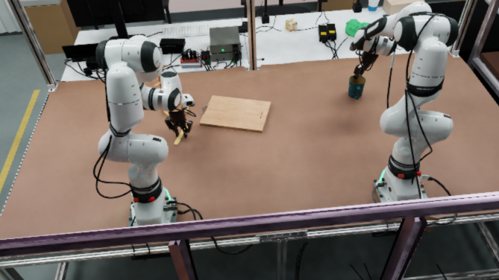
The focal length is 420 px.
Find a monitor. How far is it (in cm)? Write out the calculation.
Location: (118, 0)
Opposite edges: (69, 7), (162, 0)
Size in pixels = sqrt((162 - 69)^2 + (7 - 0)^2) = 93 px
Physical size: about 56.0 cm
Depth = focal length * physical size / size in pixels = 420 * 56.0 / 93 = 252.9 cm
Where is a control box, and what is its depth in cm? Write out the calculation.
Location: (222, 42)
Opposite edges: (209, 48), (240, 46)
Size in pixels = sqrt((240 - 209)^2 + (48 - 46)^2) = 31 px
Physical size: about 18.4 cm
Depth = focal length * physical size / size in pixels = 420 * 18.4 / 31 = 249.3 cm
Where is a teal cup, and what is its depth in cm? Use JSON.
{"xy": [356, 88], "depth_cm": 220.8}
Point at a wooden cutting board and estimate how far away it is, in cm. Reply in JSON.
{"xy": [238, 119], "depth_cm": 215.7}
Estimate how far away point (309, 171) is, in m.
1.918
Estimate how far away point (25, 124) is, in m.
3.382
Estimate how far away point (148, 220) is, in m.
1.666
